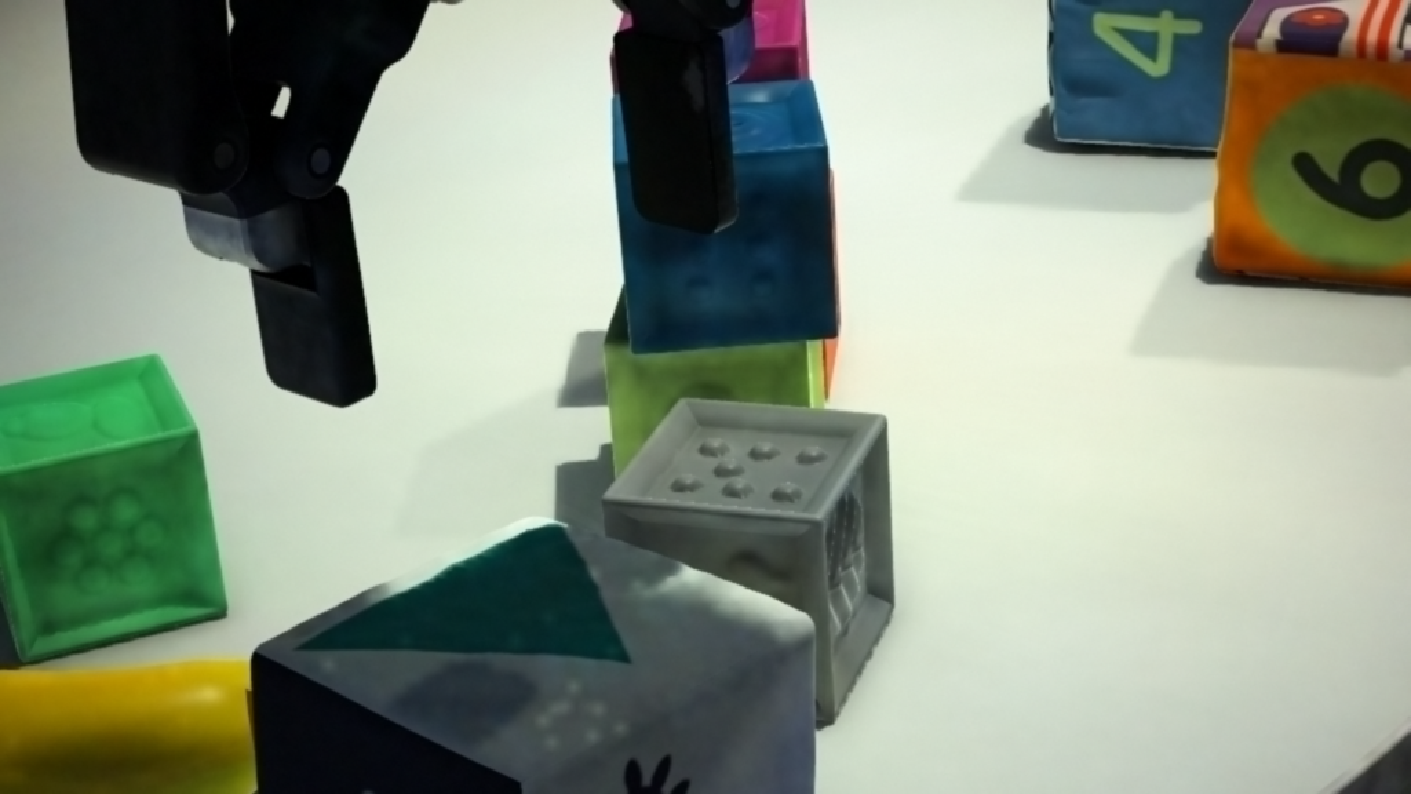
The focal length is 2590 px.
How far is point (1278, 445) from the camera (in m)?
0.717
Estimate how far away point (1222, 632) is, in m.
0.629
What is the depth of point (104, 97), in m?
0.396
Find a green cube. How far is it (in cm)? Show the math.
Position in the image: (116, 458)
Edges: (70, 370), (125, 638)
Apparent size = √((125 - 70)² + (638 - 370)²) = 274 px
True size ≈ 7.5 cm
Depth = focal length · true size / apparent size = 2590 · 7.5 / 274 = 70.9 cm
